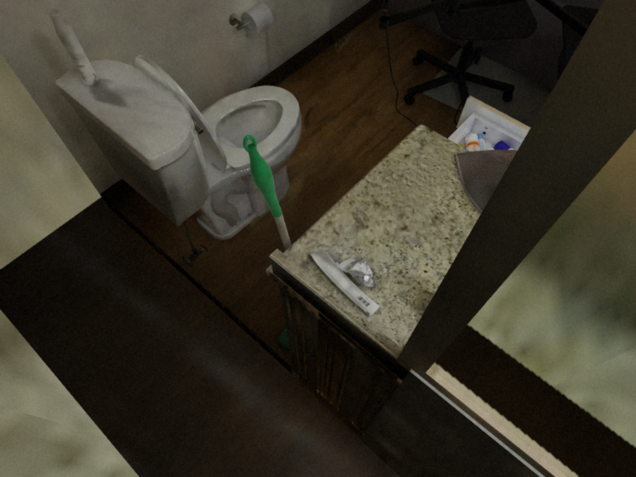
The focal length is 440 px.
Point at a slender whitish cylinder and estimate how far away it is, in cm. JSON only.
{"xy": [86, 67], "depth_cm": 122.1}
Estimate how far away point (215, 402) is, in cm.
157.8
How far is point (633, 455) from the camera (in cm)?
47.0
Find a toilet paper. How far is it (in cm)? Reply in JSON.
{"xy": [256, 13], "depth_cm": 189.9}
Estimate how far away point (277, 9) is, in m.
2.110
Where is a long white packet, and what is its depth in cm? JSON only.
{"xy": [363, 298], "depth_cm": 88.6}
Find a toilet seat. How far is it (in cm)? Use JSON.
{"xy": [219, 108], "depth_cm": 174.4}
